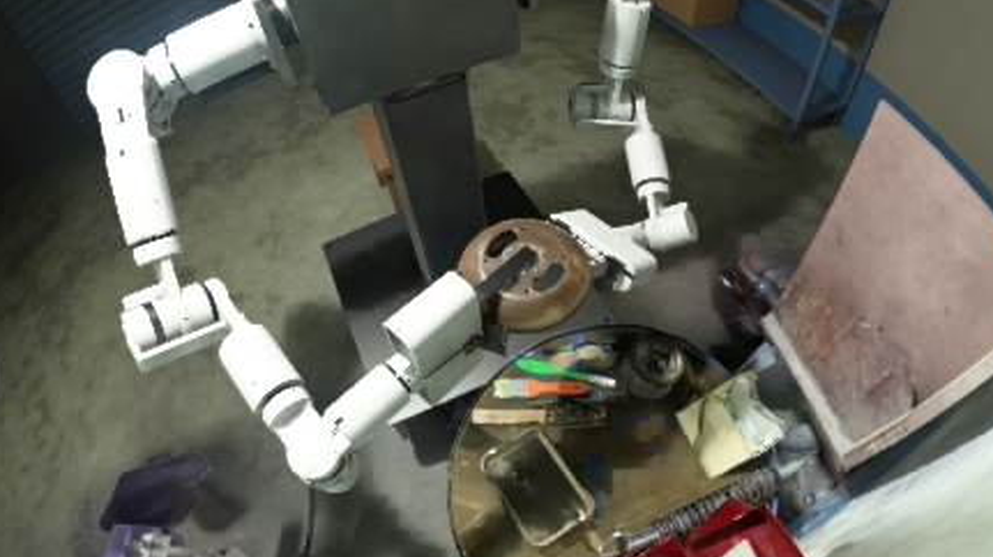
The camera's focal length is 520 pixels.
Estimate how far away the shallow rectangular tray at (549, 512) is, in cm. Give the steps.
Real size ≈ 12.2 cm
Edge pixels: (504, 507), (568, 464)
Size in the image = √((568 − 504)² + (507 − 464)²) = 77 px
Distance = focal length × real size / size in the image = 520 × 12.2 / 77 = 82.4 cm
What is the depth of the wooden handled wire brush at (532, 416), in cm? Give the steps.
Real size ≈ 22.5 cm
Edge pixels: (472, 416), (605, 416)
Size in the image = 605 − 472 = 133 px
Distance = focal length × real size / size in the image = 520 × 22.5 / 133 = 88.0 cm
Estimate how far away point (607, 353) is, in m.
0.898
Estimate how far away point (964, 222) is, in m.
0.376
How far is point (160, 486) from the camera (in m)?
1.295
